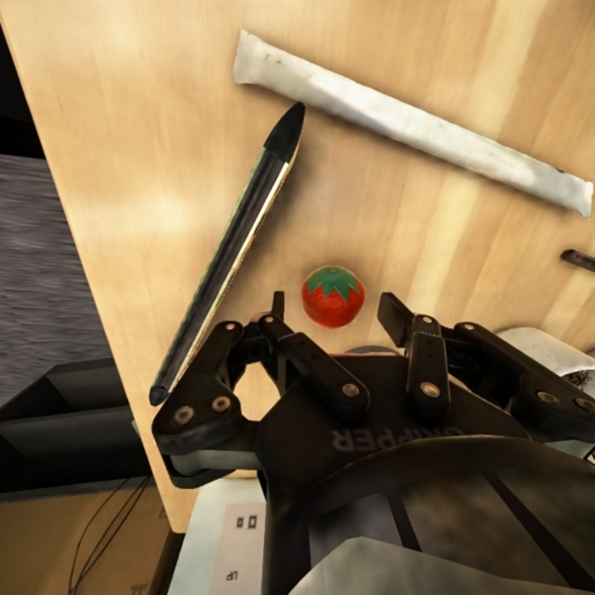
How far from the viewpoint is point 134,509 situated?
0.679 metres

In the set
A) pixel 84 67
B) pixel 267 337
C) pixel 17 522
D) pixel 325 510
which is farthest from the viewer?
pixel 17 522

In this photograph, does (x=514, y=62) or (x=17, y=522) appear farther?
(x=17, y=522)

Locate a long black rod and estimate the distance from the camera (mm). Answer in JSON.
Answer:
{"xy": [231, 241], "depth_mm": 128}

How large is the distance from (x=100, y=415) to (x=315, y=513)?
148.9 cm

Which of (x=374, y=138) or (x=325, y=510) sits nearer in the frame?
(x=325, y=510)

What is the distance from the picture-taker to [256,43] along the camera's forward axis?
117mm

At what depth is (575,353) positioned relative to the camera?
16.8 centimetres

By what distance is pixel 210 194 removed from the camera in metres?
0.155

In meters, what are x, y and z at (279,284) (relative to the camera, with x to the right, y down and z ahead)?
(-0.015, -0.010, 0.184)

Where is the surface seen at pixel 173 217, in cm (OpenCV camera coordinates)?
(-8.8, -5.7, 16.0)

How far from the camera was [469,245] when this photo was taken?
175mm

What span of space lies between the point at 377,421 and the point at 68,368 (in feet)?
6.377

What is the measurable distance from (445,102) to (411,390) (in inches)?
6.71

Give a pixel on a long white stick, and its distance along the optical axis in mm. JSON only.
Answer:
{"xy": [514, 171], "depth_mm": 143}

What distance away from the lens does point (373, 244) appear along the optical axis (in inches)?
6.79

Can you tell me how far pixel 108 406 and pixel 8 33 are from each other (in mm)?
1900

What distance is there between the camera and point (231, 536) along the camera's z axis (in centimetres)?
24.4

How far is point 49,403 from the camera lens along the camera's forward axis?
1.326 m
